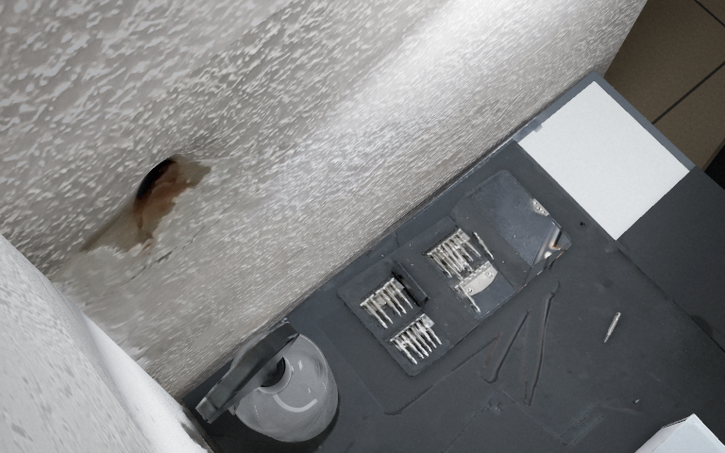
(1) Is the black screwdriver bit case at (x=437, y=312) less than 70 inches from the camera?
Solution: Yep.
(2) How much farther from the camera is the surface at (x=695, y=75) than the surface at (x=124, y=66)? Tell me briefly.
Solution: Looks like 53.6 inches.
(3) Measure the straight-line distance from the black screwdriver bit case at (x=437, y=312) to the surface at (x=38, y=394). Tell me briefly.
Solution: About 23.5 inches, straight-line.
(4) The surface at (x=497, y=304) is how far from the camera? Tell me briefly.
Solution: Looks like 31.5 inches.
